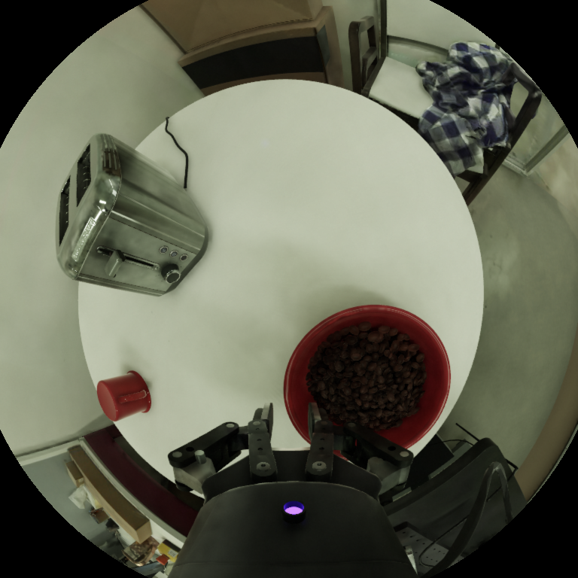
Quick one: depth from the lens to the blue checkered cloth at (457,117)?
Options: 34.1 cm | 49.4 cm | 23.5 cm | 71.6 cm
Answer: 34.1 cm
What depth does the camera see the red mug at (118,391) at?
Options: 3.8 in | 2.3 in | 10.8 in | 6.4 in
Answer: 10.8 in
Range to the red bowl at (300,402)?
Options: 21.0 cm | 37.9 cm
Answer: 21.0 cm
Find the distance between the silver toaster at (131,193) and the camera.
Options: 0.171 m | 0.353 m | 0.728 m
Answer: 0.171 m
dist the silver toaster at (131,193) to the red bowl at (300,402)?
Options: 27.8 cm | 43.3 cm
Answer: 27.8 cm
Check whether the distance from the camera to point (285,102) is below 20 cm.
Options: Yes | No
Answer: No
